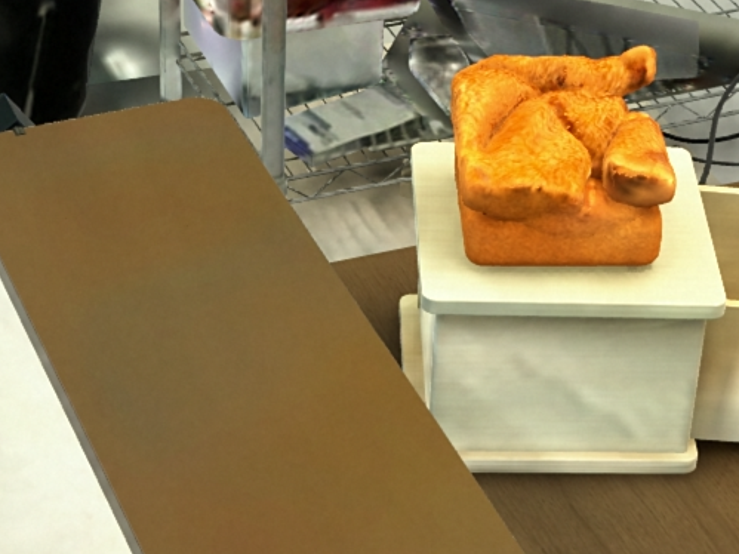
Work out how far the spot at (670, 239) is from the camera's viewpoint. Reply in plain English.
It's about 121.0 cm away.
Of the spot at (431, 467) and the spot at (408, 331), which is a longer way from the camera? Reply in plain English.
The spot at (408, 331), by depth.
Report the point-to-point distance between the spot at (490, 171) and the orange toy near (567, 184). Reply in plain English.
Estimated: 3.8 cm.
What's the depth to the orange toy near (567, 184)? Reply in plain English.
The orange toy near (567, 184) sits about 115.4 cm away.
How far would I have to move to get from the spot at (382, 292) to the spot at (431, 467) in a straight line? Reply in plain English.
33.5 cm or so.
